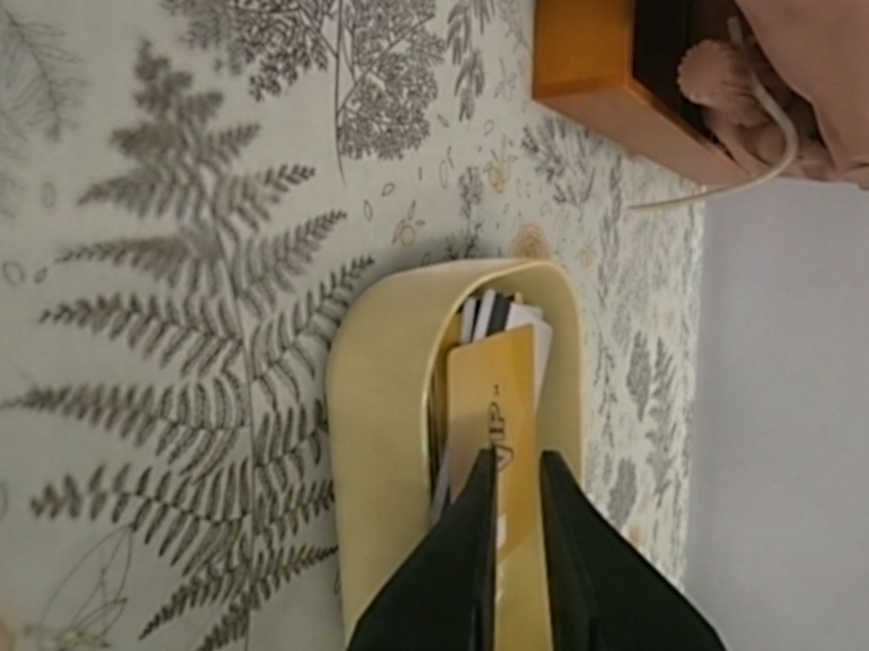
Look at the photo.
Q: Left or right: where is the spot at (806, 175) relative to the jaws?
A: right
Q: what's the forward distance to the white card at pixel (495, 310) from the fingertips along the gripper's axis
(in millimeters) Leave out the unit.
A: 26
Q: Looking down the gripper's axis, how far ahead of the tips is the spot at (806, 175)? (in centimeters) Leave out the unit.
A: 11.5
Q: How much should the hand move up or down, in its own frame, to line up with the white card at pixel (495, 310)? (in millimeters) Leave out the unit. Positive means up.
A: 52
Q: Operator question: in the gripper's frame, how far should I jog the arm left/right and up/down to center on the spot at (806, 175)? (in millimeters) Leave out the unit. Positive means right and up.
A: (149, 102)
